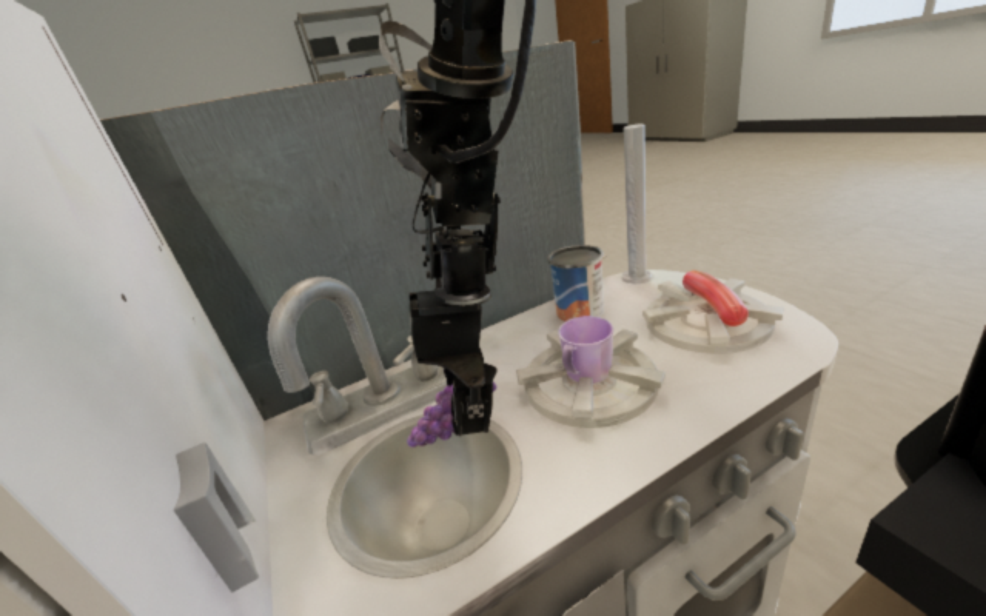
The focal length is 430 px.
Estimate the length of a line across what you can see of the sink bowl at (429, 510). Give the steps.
True size ≈ 15.9 cm
Edges: (331, 541), (517, 448)
Size in the image = sqrt((517 - 331)^2 + (541 - 448)^2) = 208 px
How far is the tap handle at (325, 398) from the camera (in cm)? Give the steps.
True size ≈ 5.2 cm
Edges: (311, 375), (339, 420)
Size in the image = sqrt((339 - 311)^2 + (420 - 375)^2) = 53 px
Depth = focal length * true size / size in the image = 430 * 5.2 / 53 = 42.2 cm
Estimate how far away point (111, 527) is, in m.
0.161
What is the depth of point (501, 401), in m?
0.429
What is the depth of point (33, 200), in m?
0.196
